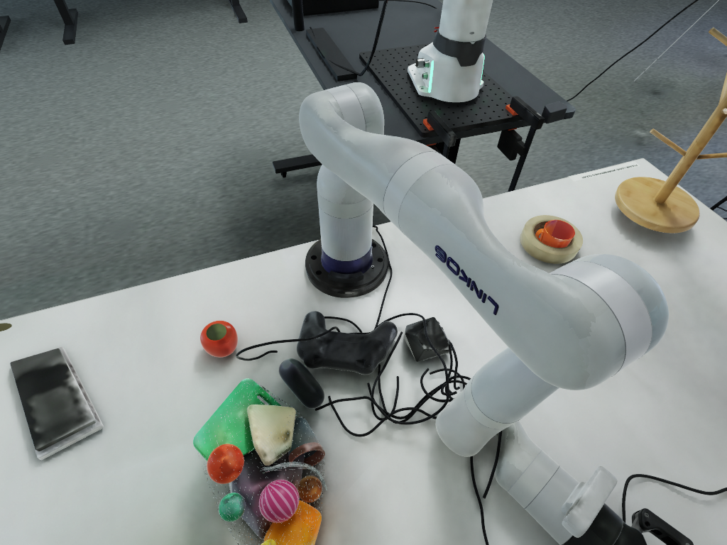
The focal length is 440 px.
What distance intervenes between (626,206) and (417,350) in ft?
1.850

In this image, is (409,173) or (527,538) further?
(527,538)

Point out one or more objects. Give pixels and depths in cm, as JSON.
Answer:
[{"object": "red orange cup", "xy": [561, 231], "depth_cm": 89.0}, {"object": "wooden mug tree", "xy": [681, 210], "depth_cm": 90.3}, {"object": "black rectangular slab", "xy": [65, 417], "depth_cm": 63.3}, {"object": "game controller", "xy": [365, 355], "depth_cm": 67.1}, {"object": "red toy tomato", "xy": [223, 338], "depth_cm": 69.3}]

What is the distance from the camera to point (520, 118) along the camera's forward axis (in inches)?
43.75

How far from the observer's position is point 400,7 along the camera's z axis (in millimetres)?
1600

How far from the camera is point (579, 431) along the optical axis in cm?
64.9

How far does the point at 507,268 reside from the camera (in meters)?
0.351

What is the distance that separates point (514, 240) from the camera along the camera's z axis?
906 millimetres

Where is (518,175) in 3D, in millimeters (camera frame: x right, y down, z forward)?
(408, -255, 1157)

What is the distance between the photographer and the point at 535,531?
564mm

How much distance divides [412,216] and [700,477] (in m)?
0.565

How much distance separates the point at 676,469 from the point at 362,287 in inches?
21.22

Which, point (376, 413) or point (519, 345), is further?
point (376, 413)

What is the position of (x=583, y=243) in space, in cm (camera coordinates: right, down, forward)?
(45.1, -6.1, 90.4)

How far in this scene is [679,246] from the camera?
90.1 centimetres

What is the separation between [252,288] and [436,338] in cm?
34.9

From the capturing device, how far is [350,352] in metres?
0.679

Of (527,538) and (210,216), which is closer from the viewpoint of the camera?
(527,538)
